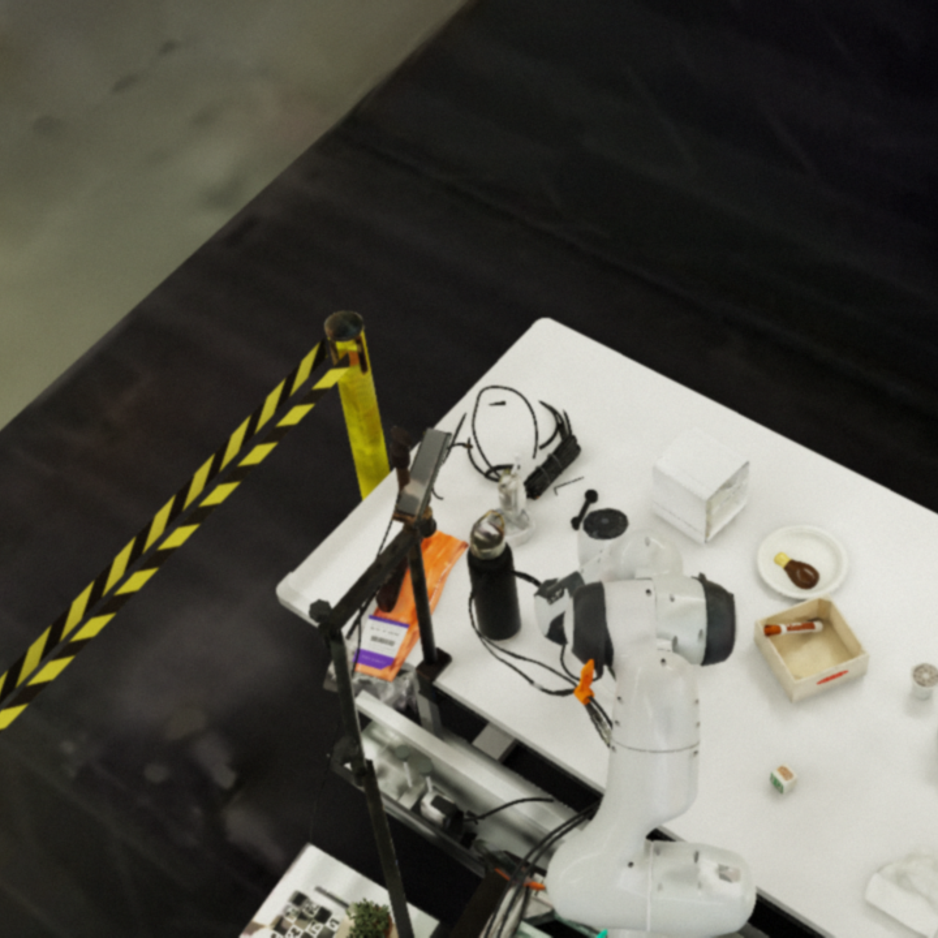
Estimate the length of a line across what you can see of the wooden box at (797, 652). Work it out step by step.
Physical size ≈ 14.7 cm
Opposite edges: (767, 664), (854, 630)
Size in the image = √((854 - 767)² + (664 - 630)²) = 93 px
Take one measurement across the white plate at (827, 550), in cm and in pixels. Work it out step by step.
Physical size ≈ 15.3 cm
Opposite edges: (756, 562), (849, 562)
Size in the image = 849 - 756 = 93 px
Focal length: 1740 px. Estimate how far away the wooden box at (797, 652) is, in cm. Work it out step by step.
Distance from the camera = focal length · physical size / size in the image = 1740 · 14.7 / 93 = 275.0 cm
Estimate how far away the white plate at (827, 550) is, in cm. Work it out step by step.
Distance from the camera = focal length · physical size / size in the image = 1740 · 15.3 / 93 = 286.3 cm
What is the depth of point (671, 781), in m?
2.09
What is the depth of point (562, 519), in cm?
304.7
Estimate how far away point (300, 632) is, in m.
3.88
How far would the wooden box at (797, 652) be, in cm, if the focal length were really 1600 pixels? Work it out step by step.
Distance from the camera = focal length · physical size / size in the image = 1600 · 14.7 / 93 = 252.9 cm
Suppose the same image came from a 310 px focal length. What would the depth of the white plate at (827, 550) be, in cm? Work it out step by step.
Distance from the camera = focal length · physical size / size in the image = 310 · 15.3 / 93 = 51.0 cm
